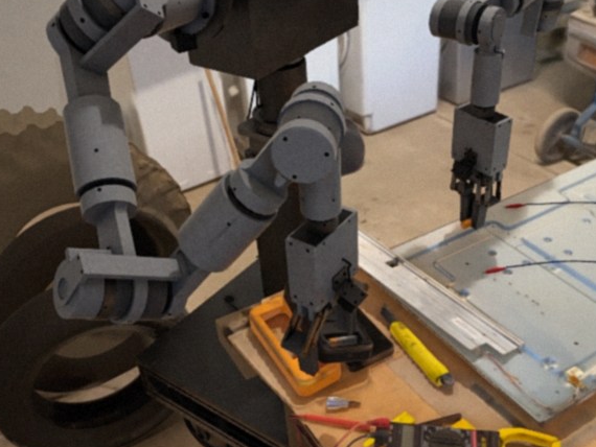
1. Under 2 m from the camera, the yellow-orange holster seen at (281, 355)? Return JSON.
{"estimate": true}
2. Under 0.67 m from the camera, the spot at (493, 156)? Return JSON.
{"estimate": false}
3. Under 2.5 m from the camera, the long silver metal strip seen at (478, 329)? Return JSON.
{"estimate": true}
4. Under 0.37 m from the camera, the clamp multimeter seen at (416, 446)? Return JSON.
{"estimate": false}
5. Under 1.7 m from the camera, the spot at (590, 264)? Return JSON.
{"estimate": true}
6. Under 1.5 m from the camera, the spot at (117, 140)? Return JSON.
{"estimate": true}
